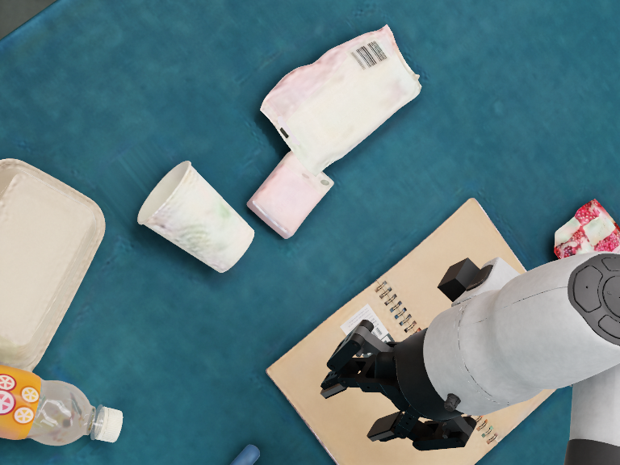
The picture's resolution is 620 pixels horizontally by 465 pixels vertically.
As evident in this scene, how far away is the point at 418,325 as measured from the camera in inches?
54.33

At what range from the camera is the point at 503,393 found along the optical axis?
1009 millimetres

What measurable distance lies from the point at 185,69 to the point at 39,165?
17.6 cm

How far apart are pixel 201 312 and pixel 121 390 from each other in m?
0.108

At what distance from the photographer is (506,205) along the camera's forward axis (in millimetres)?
1450

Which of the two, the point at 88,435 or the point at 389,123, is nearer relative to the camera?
the point at 88,435

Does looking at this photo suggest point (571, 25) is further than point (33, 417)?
Yes

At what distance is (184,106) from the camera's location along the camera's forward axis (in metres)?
1.332

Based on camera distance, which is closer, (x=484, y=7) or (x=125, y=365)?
(x=125, y=365)

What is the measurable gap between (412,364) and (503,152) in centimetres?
44.9

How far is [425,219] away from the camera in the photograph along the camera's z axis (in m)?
1.411

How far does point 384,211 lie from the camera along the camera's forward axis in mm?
1395

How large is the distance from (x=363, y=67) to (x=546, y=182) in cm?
25.0

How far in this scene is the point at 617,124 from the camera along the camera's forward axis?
1.521 m

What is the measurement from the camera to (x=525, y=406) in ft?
4.638

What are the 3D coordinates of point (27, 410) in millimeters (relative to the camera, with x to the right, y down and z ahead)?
(-243, 153, 1169)

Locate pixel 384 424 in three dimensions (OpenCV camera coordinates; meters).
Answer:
(0.066, 0.169, 1.196)

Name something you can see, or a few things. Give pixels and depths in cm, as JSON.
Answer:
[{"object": "white paper cup", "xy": [179, 199], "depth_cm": 124.2}, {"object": "small pink block", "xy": [295, 190], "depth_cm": 133.6}, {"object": "plastic bottle", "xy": [35, 412], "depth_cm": 117.3}]
